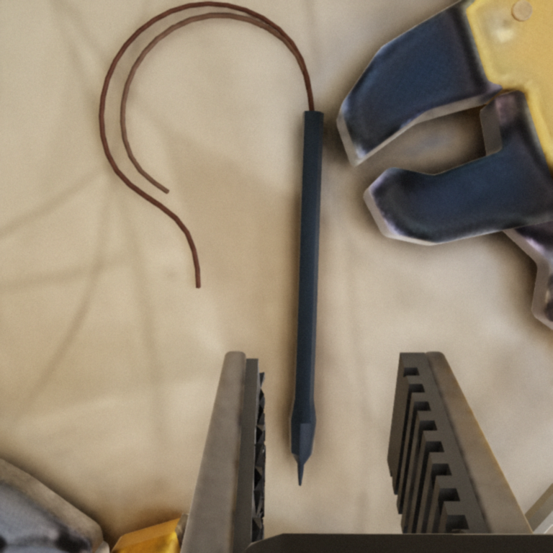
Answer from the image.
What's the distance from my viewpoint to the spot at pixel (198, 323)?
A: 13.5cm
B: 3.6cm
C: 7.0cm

A

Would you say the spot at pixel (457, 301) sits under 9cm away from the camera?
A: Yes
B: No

B

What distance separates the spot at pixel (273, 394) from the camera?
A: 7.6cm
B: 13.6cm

B

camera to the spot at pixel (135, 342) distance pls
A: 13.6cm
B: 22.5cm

A

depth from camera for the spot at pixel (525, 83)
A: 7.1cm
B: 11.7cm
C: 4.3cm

B

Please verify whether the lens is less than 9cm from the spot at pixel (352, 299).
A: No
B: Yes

A

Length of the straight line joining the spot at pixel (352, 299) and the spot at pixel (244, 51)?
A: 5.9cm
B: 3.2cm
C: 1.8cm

A

